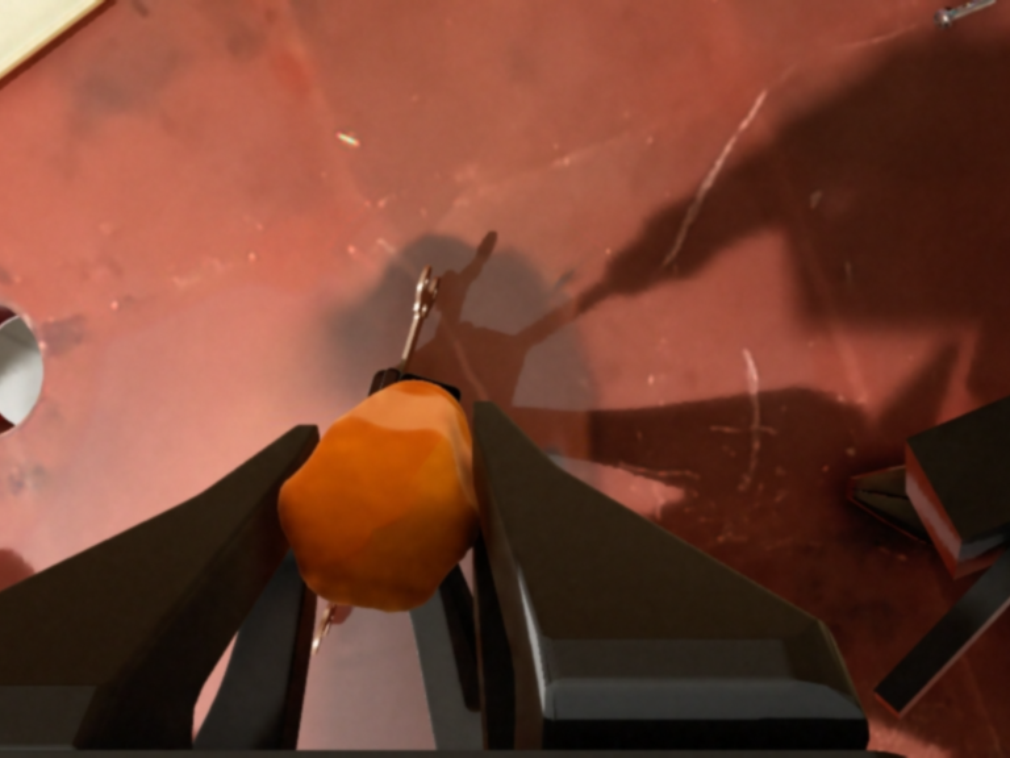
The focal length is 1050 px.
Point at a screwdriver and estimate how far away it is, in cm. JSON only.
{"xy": [342, 504], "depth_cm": 10.1}
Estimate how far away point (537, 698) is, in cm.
6.7
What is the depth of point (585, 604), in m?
0.070
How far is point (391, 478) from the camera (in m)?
0.101
